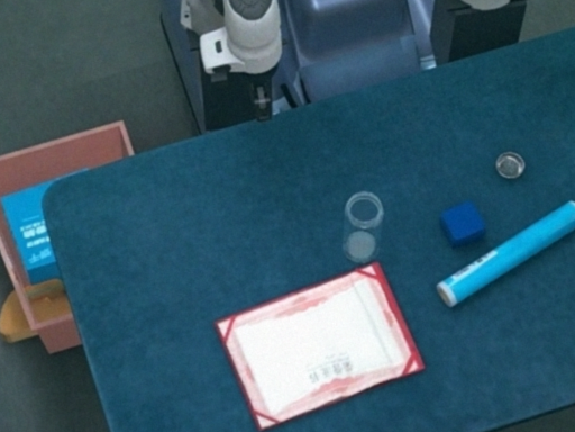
Along the camera's viewing axis, the bright blue long roll near <449, 289> is 3.36 m out.
Along the camera's viewing axis, the spot at <226, 192> is 3.48 m out.
The distance from the camera to the silver strainer near <505, 162> comes out to 3.51 m.
The distance between the lens and the spot at <111, 300> is 3.40 m.
Straight-line distance, the bright blue long roll near <449, 289> to the spot at <253, 5>: 0.72 m.
The clear cylindrical container near <362, 205> has a depth from the camera of 3.33 m.
The camera sees the blue block near <468, 230> at a depth of 3.39 m.
Of the spot at <253, 5> and the spot at <157, 197>, the lower depth value goes to the spot at <253, 5>.
